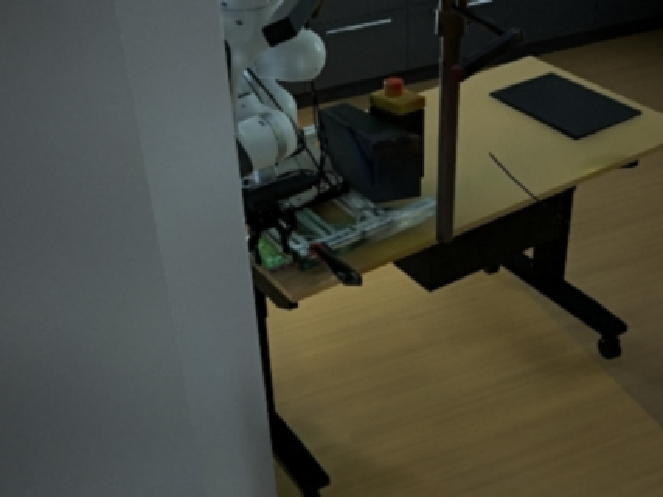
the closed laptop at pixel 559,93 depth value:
2.54 meters
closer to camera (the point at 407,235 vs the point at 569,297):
the point at 407,235
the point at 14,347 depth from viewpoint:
0.81 meters
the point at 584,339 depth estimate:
2.81 meters
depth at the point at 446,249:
2.22 meters
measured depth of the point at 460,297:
3.01 meters
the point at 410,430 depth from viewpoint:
2.53 meters
